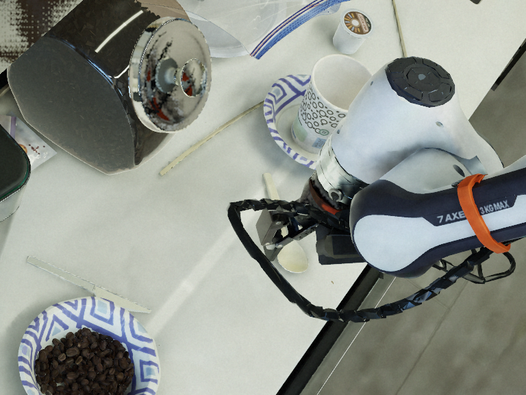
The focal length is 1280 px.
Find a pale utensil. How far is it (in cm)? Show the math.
Pixel: (74, 280)
Endpoints: (27, 259), (143, 312)
Apparent span = √((143 − 27)² + (312 − 259)²) = 128 px
Real span ≈ 14.3 cm
Depth = focal length × real span / apparent span = 1280 × 14.3 / 128 = 143.0 cm
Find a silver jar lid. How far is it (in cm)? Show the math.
Pixel: (160, 90)
Endpoints: (170, 16), (170, 132)
Apparent span = 132 − 16 = 116 px
Real span ≈ 13.0 cm
Depth = focal length × real span / apparent span = 1280 × 13.0 / 116 = 143.4 cm
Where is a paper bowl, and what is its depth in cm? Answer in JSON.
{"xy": [120, 322], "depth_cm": 139.8}
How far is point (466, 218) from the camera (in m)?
1.16
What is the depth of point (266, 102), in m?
1.62
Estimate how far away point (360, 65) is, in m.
1.60
